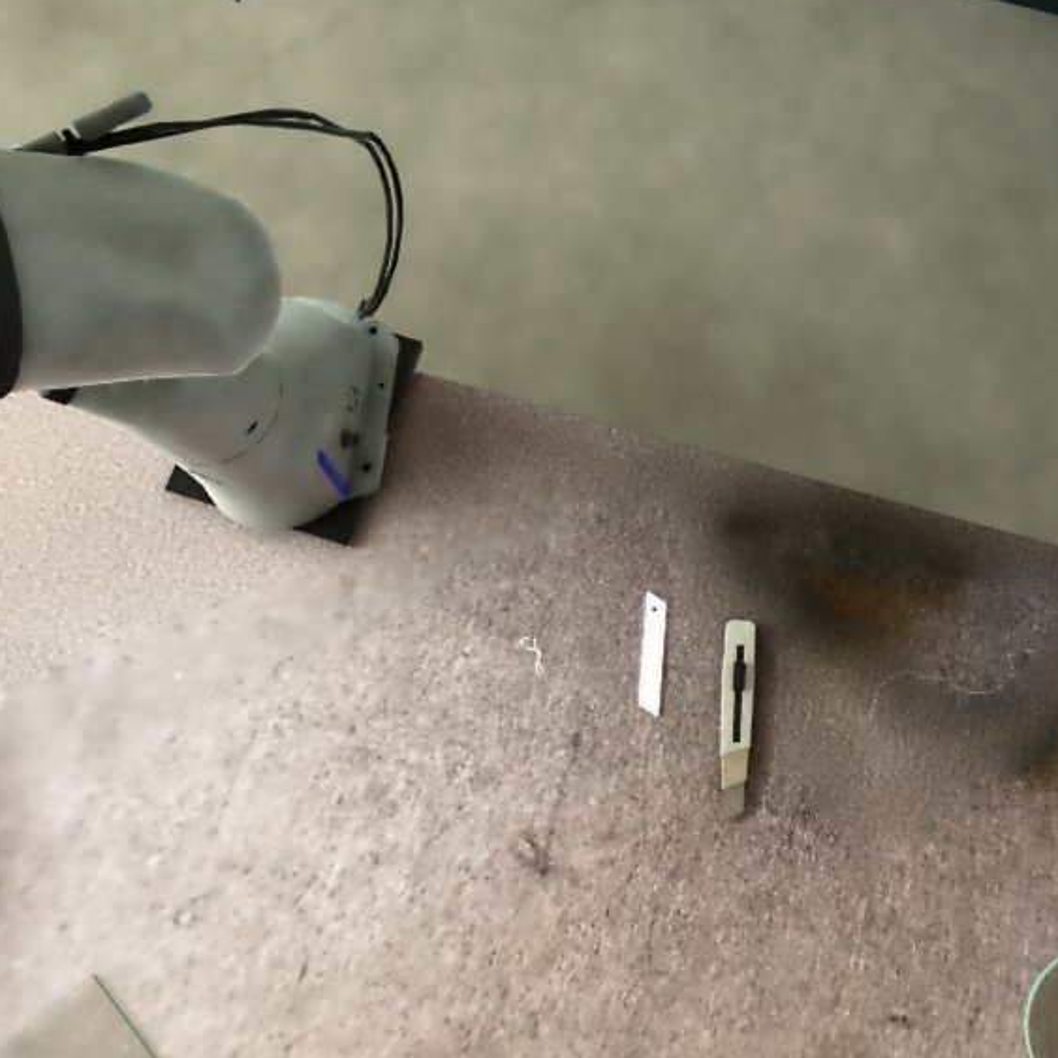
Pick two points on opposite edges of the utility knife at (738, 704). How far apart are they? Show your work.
Real size ≈ 16.5 cm
Edge pixels: (738, 620), (738, 813)
Size in pixels = 813 − 620 = 193 px
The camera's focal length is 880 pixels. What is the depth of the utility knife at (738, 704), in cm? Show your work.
Distance = focal length × real size / size in pixels = 880 × 16.5 / 193 = 75.2 cm
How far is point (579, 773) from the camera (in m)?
0.759
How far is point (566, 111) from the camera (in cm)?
178.2
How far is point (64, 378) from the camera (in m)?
0.434
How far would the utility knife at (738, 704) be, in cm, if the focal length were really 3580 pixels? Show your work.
Distance = focal length × real size / size in pixels = 3580 × 16.5 / 193 = 306.1 cm
